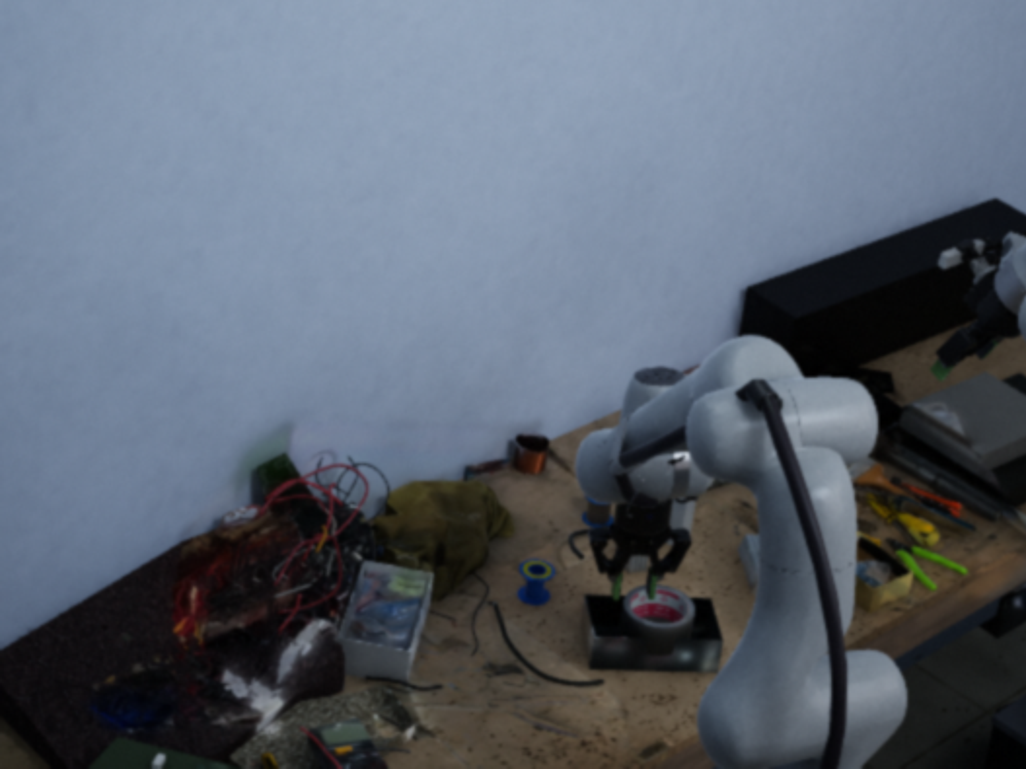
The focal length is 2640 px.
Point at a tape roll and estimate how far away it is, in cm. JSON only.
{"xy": [635, 612], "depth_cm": 366.9}
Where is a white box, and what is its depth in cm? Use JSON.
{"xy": [363, 666], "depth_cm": 353.0}
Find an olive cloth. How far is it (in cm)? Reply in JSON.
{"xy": [442, 514], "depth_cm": 379.7}
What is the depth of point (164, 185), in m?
3.271
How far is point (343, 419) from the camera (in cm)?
371.8
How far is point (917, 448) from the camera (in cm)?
416.5
